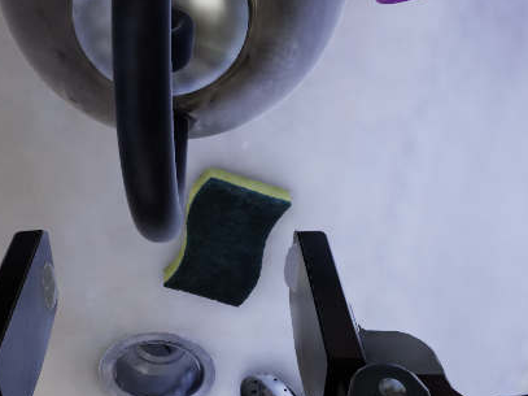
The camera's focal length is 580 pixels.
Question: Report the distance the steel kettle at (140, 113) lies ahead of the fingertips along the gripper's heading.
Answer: That'd be 41 millimeters.

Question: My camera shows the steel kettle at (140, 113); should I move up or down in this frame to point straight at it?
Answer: The gripper should go up.

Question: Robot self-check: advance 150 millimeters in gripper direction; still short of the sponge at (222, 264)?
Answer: Yep.

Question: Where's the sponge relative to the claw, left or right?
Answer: That's right.

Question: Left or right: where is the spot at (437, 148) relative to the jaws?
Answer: Looks like right.

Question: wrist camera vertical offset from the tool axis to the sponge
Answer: I'd say 222 millimeters down.

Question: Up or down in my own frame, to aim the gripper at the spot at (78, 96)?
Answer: Go down.

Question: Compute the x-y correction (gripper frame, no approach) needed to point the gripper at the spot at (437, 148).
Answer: Move 176 millimeters right and 114 millimeters down.

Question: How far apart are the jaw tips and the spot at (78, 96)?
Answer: Looks like 170 millimeters.

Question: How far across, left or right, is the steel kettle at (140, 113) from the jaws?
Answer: From here, 10 millimeters left.

